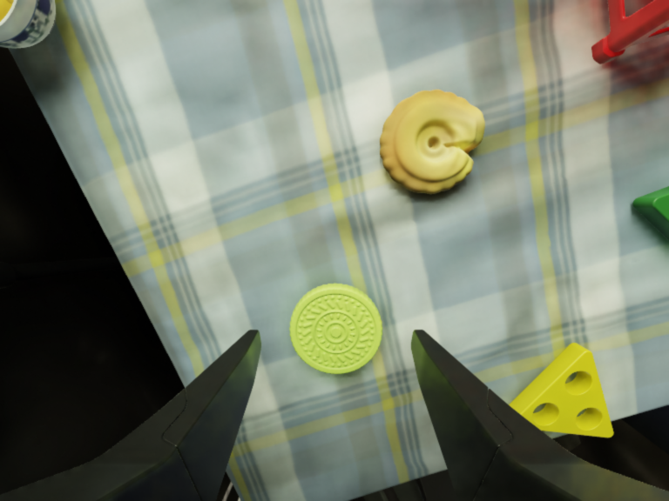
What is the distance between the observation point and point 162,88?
10.8 centimetres

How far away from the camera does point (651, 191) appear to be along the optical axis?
0.115 meters

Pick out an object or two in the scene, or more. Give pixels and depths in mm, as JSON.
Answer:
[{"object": "red stool", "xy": [650, 22], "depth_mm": 87}, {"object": "light green disc", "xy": [322, 324], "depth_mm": 119}, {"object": "yellow triangle", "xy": [550, 392], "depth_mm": 124}, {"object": "small tart", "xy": [415, 136], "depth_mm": 103}]

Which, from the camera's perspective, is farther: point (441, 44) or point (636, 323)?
point (636, 323)

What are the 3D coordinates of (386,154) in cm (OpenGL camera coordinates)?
(2.2, 4.0, -10.7)

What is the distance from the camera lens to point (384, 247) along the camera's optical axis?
4.75 inches

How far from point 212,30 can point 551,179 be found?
160 millimetres

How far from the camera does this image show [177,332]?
128mm

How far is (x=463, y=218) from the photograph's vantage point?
0.387ft

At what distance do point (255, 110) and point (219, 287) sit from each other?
8.3 centimetres

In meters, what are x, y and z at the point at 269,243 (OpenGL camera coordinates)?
(-0.031, 0.003, -0.120)

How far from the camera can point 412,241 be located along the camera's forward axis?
0.121 meters

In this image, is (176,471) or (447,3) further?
(447,3)

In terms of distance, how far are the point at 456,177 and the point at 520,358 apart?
0.326 feet

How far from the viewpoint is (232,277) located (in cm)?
12.3

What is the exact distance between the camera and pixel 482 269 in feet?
0.403

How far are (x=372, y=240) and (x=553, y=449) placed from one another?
0.086m
